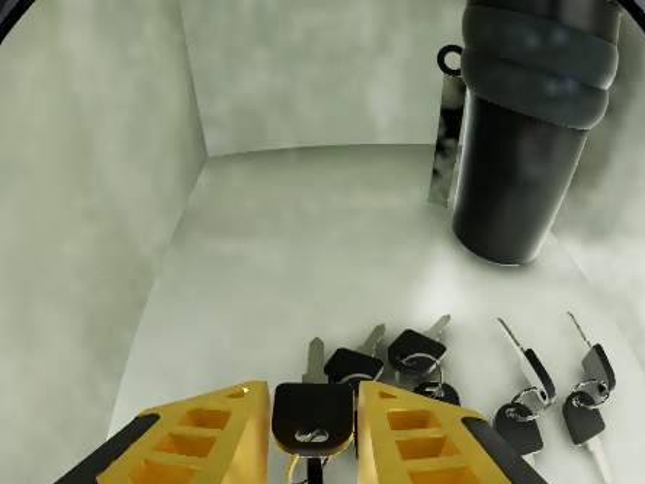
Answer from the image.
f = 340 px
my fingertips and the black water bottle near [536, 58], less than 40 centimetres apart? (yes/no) yes
